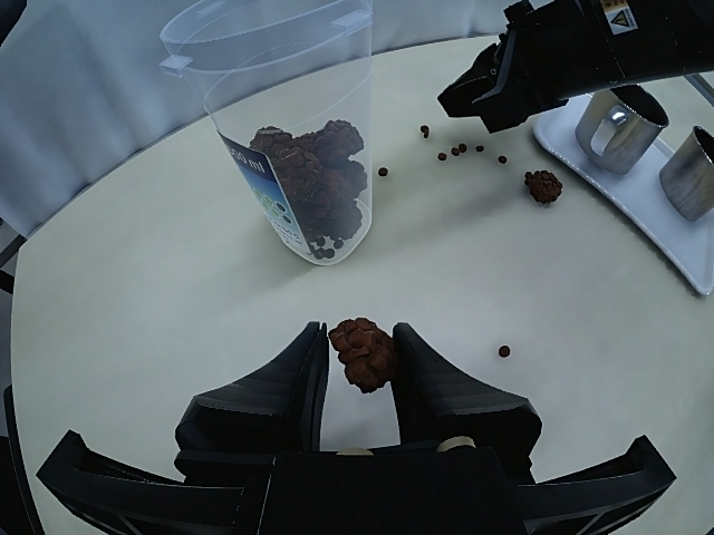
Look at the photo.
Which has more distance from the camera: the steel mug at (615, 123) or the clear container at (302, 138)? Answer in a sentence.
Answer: As for the clear container at (302, 138) and the steel mug at (615, 123), the farther away is the steel mug.
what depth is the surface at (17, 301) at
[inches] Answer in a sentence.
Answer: The surface at (17, 301) sits 9.1 inches from the camera.
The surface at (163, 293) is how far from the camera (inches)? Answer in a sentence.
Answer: The distance from the camera to the surface at (163, 293) is 8.7 inches.
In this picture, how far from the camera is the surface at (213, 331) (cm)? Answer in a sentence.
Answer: The surface at (213, 331) has a depth from the camera of 20.7 centimetres.
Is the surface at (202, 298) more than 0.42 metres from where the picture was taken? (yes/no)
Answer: No
